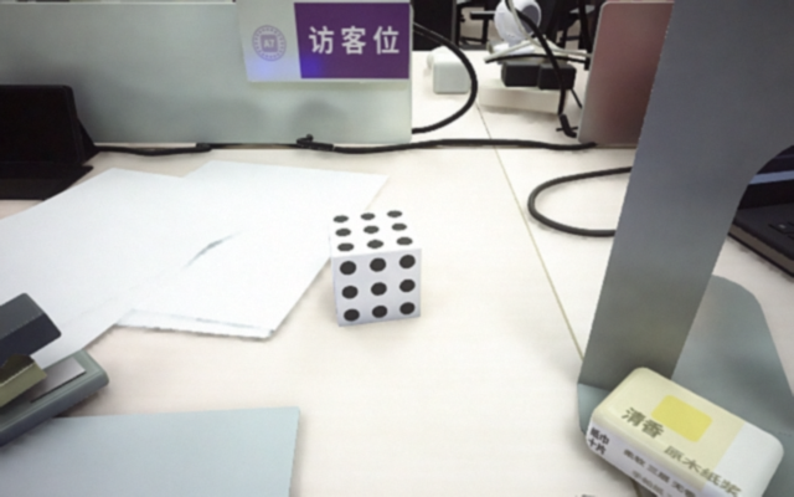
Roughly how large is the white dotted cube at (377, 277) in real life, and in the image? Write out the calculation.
Actual size ≈ 7.9 cm
Endpoints: (371, 210), (382, 321)
Apparent size = √((382 - 371)² + (321 - 210)²) = 112 px
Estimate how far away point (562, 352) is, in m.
0.322
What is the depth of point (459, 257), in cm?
41.5
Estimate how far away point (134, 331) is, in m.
0.341
